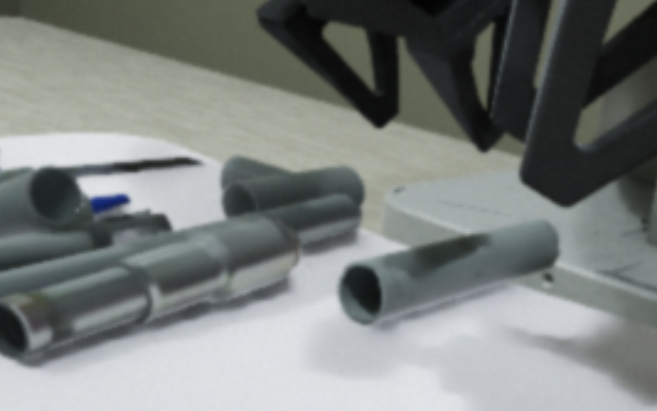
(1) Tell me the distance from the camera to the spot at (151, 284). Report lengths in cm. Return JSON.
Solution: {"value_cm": 39.1}
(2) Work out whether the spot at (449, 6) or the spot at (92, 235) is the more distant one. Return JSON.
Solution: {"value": "spot at (92, 235)"}
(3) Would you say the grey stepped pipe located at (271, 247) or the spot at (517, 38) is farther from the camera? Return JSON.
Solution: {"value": "grey stepped pipe located at (271, 247)"}
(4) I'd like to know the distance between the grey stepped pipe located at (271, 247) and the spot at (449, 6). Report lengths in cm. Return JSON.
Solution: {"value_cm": 14.0}
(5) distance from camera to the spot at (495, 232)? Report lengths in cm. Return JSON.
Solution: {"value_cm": 49.1}
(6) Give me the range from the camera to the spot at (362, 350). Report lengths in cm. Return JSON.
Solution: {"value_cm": 40.1}
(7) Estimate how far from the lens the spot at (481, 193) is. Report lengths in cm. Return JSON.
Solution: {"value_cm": 74.6}
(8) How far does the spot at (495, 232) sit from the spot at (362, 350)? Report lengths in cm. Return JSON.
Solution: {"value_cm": 12.1}
